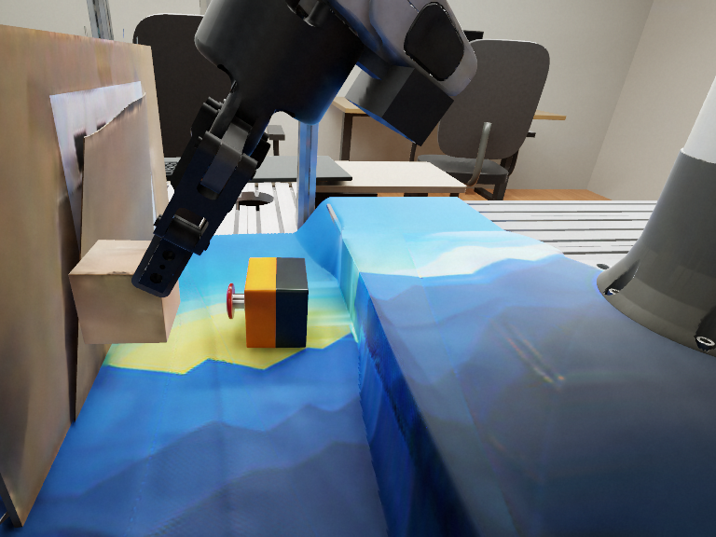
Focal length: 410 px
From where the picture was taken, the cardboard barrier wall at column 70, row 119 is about 12 in away.
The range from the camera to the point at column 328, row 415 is 14 in.
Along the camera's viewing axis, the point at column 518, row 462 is 10 in out.
